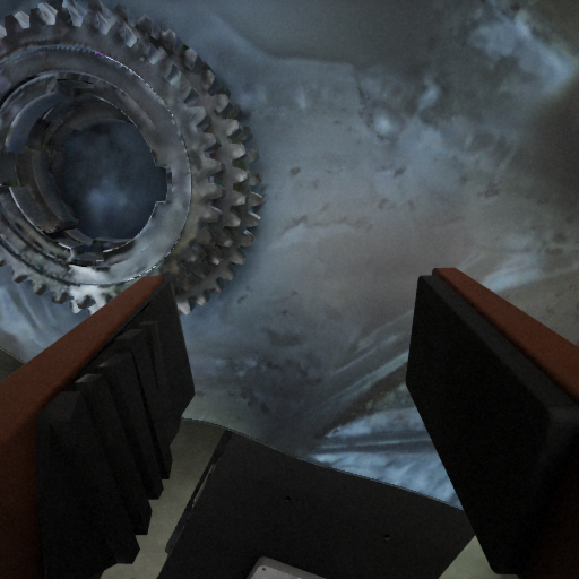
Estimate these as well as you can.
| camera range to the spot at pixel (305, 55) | 11.8 cm |
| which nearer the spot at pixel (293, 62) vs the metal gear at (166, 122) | the metal gear at (166, 122) |
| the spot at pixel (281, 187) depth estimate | 13.0 cm |
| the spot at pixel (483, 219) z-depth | 13.3 cm |
